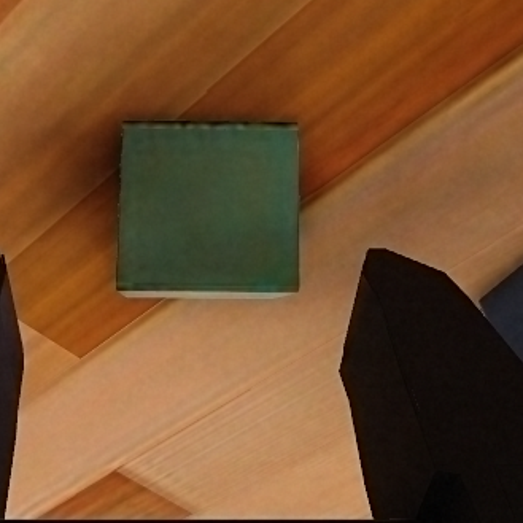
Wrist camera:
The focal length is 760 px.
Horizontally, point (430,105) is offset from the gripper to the right.
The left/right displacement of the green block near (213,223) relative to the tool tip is 5 mm to the right.
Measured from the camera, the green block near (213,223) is 122 mm away.
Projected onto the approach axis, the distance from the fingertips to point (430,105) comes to 26 mm.
